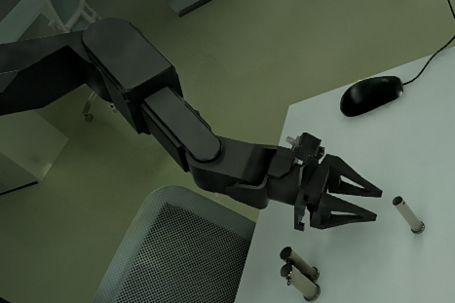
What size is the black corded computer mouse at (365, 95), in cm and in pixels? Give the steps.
Physical size ≈ 11.4 cm
Endpoints: (340, 106), (401, 80)
Apparent size = √((401 − 340)² + (106 − 80)²) = 66 px
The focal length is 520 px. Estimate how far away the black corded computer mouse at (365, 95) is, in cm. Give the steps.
Depth = focal length × physical size ÷ apparent size = 520 × 11.4 ÷ 66 = 89.8 cm
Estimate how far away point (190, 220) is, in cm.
83.6
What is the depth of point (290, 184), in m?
0.673
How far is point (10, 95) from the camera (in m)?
0.784
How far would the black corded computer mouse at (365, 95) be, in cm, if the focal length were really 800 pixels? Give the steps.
Depth = focal length × physical size ÷ apparent size = 800 × 11.4 ÷ 66 = 138.2 cm
